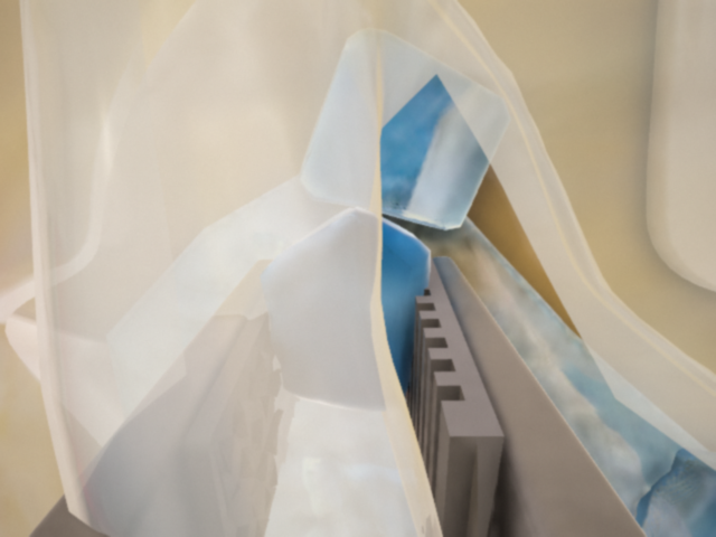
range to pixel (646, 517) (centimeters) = 10.5
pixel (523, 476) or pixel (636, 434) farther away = pixel (636, 434)
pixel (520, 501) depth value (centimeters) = 2.8
